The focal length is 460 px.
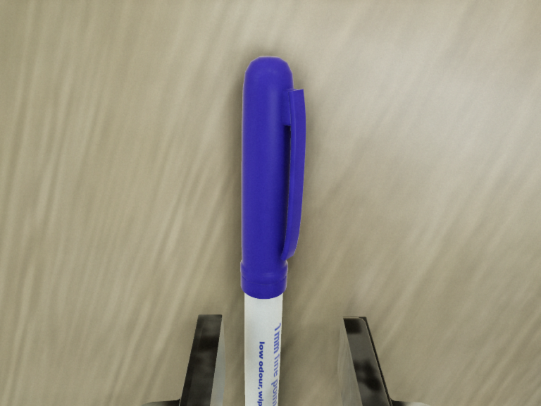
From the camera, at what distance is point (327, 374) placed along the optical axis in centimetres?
15.3

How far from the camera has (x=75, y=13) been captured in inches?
4.24

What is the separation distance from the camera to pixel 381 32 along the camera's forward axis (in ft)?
0.36

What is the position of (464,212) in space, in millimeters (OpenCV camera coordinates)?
(55, 3, 130)

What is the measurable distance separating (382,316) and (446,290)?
2.1 centimetres

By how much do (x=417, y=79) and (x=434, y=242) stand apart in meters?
0.05

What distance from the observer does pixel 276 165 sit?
10.9cm

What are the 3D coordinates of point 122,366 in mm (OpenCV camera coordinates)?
(-49, 54, 150)

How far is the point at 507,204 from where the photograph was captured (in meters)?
0.13

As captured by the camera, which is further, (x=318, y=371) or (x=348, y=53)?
(x=318, y=371)

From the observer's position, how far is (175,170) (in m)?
0.12

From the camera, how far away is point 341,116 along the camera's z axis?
0.12m

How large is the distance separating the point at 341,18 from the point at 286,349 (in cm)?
10.0

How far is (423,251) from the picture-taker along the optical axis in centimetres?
13.5

